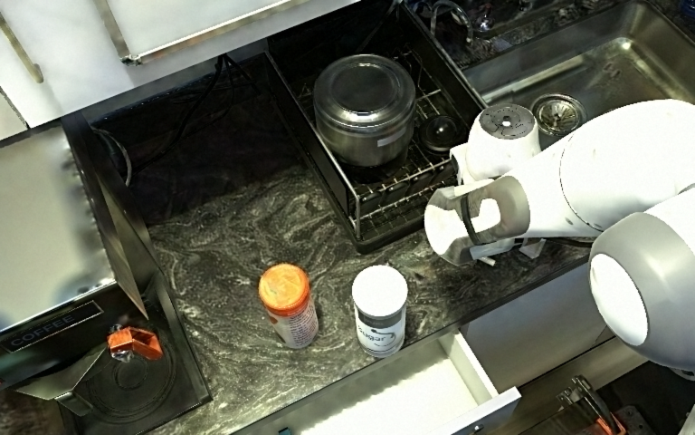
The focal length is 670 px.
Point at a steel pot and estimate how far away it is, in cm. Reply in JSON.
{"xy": [366, 115], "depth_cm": 104.0}
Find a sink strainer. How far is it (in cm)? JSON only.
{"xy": [554, 113], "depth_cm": 152.0}
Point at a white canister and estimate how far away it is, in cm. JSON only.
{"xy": [385, 343], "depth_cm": 102.9}
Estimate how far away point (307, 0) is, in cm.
79.4
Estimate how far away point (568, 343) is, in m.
1.72
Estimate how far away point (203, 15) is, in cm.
74.7
